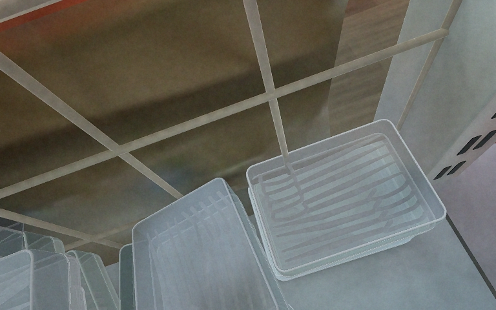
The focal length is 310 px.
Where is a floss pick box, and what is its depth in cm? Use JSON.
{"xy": [352, 201], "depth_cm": 14.4}
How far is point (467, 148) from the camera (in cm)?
14.1
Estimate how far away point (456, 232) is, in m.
0.175
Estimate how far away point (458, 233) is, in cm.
17.5
